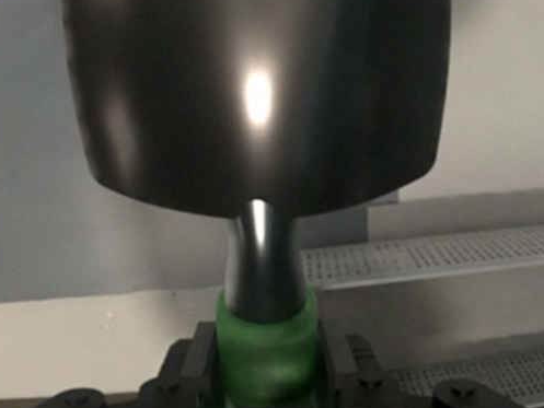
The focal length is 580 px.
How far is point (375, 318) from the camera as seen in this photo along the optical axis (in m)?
0.35

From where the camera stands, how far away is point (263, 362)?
0.12m

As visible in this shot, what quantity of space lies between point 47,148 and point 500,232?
0.27 metres

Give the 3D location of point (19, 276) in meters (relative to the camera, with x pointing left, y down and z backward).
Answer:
(0.157, 0.042, -0.333)

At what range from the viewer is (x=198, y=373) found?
120 millimetres

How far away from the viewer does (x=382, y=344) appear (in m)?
0.35

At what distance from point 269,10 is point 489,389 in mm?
83

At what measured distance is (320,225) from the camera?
13.08 inches

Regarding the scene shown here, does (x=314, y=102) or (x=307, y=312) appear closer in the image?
(x=314, y=102)

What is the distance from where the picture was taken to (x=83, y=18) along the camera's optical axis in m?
0.10

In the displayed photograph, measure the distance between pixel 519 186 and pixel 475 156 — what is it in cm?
3.6

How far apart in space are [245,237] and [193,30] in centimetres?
4.2

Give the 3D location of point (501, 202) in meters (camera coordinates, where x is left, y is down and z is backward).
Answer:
(-0.139, -0.003, -0.332)

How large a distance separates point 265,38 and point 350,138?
2.5cm

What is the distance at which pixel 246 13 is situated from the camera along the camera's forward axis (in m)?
0.10

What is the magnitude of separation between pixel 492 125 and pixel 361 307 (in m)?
0.14

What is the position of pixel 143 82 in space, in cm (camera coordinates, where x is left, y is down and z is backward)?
(2.3, -2.3, -10.4)

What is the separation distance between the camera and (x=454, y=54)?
30.5 cm

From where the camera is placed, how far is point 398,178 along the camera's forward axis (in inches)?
4.60
